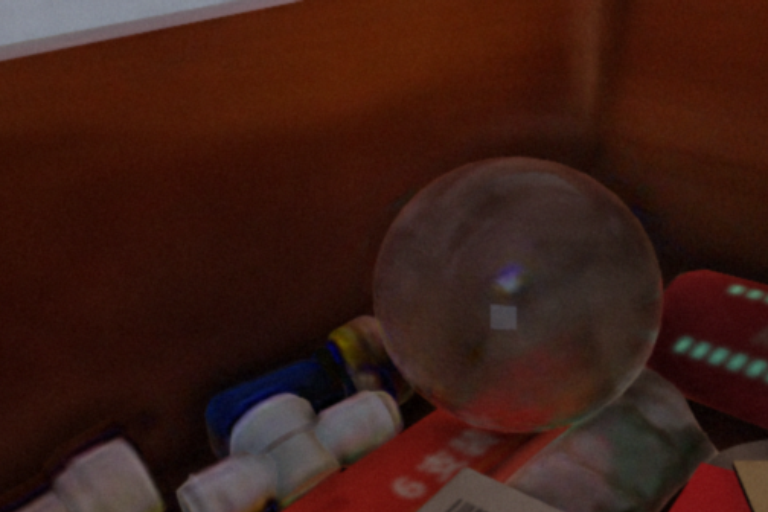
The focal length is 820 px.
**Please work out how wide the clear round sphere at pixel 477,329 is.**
Around 5.9 centimeters.

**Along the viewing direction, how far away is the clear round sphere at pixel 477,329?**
Around 15.8 centimeters.

